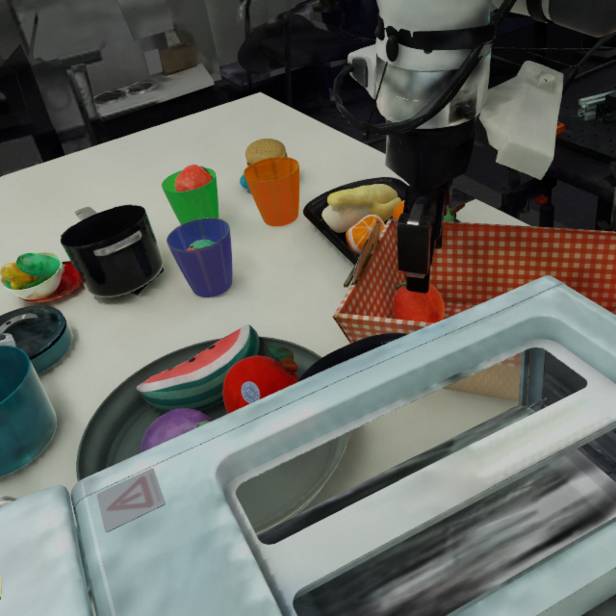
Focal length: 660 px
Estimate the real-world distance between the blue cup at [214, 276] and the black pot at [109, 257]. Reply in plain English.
I'd say 13.1 centimeters.
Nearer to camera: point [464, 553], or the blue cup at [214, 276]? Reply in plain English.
Point [464, 553] is nearer the lens.
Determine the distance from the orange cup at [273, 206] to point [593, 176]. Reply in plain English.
They're about 42.7 centimeters apart.
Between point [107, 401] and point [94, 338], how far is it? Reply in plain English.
It's about 17.5 centimeters.
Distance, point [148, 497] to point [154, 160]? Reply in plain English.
The distance is about 100.5 centimeters.
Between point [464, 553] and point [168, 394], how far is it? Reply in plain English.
34.6 centimeters or so.
